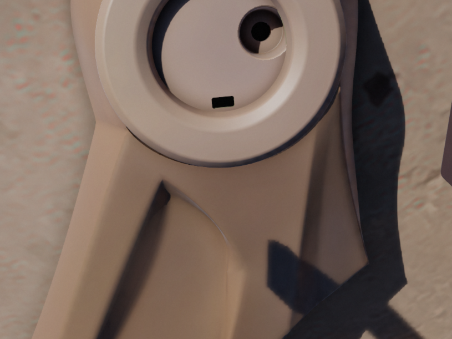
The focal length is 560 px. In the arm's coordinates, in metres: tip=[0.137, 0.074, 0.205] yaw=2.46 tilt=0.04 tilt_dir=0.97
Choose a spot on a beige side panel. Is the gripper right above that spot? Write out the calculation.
Beige side panel: pixel (197, 183)
Where the gripper would land: (172, 3)
Gap right in the image ≈ 0.009 m
Gap up in the image ≈ -0.062 m
Image right, in the arm's axes = (cos(yaw), sin(yaw)) = (cos(2.46), sin(2.46)) = (-0.777, 0.630)
Image up, in the arm's axes = (-sin(yaw), cos(yaw)) = (-0.630, -0.777)
Move = gap right × image right + gap up × image up = 0.009 × (-0.777, 0.630) + (-0.062) × (-0.630, -0.777) = (0.032, 0.054) m
Target = tip + move = (0.137, 0.074) + (0.032, 0.054) = (0.169, 0.128) m
Length of the move = √(0.032² + 0.054²) = 0.063 m
Lined up (within 0.02 m)? 0.063 ≥ 0.02, so no
